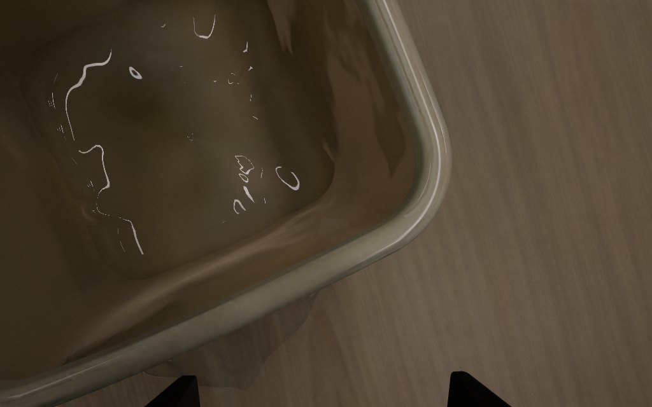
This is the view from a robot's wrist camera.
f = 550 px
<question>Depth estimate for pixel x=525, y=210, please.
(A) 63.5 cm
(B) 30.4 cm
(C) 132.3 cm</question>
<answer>(B) 30.4 cm</answer>
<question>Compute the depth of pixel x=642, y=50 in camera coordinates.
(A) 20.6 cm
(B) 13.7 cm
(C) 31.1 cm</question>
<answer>(C) 31.1 cm</answer>
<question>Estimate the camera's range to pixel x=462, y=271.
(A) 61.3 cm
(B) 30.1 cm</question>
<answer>(B) 30.1 cm</answer>
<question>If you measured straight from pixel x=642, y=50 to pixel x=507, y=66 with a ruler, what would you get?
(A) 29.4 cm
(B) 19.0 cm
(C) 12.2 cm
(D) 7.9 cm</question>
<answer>(D) 7.9 cm</answer>
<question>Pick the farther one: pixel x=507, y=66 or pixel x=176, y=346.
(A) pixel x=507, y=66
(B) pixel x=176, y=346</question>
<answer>(A) pixel x=507, y=66</answer>
